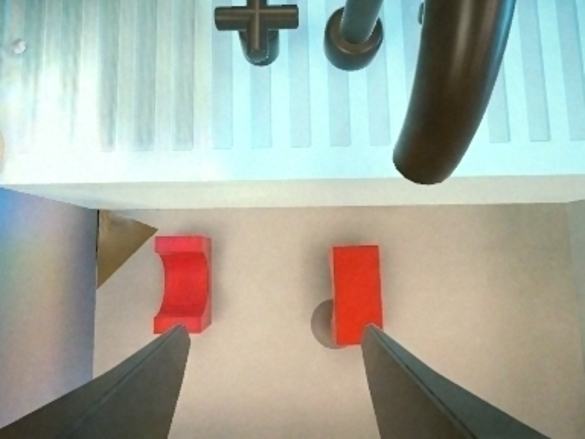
(1) How far back from the lens is the point at x=169, y=304?
Solution: 22.6 cm
(2) For this image, determine the depth of the point at x=349, y=279.
Solution: 21.7 cm
(3) How far does the point at x=130, y=224 sit from the point at x=370, y=375?
Solution: 20.3 cm
(4) the depth at the point at x=370, y=375?
Solution: 10.8 cm
(5) How far back from the lens is the point at x=328, y=326?
Solution: 24.2 cm
(6) Can you tell if the point at x=349, y=313 is more than 30 cm away from the camera?
Solution: no
